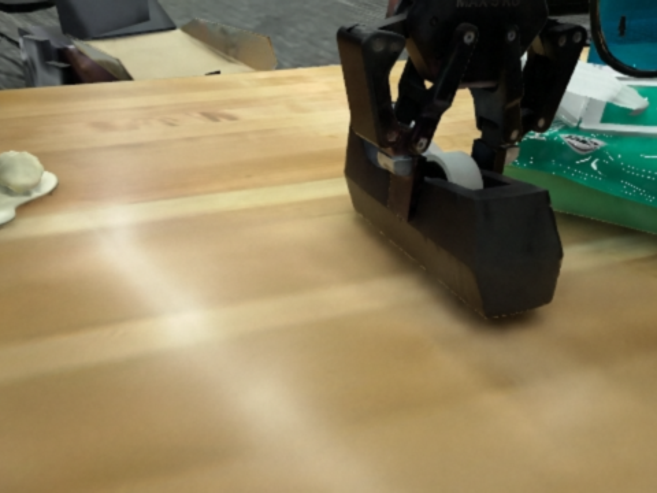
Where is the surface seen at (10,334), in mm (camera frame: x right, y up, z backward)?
(-152, -42, -368)

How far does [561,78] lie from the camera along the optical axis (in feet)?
1.394

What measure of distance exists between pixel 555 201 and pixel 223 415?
0.286 m

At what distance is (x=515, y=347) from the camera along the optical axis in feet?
1.259

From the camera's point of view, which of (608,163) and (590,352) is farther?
(608,163)

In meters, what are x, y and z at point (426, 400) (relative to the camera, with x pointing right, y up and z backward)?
(0.043, -0.068, -0.344)

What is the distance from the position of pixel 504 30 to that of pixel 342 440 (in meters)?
0.214

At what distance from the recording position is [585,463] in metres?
0.316

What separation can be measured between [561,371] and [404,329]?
0.076 metres

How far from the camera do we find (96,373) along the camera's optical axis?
0.347 meters

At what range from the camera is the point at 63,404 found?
0.327 m

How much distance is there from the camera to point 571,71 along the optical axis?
42.6cm

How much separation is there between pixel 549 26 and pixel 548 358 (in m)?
0.175

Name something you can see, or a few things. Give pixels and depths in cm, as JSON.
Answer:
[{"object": "wet wipe", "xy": [617, 93], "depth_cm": 53.8}]

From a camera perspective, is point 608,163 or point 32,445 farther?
point 608,163

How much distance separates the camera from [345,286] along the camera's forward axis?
424mm

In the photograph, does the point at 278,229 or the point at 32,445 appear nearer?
the point at 32,445

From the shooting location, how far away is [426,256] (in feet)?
1.389
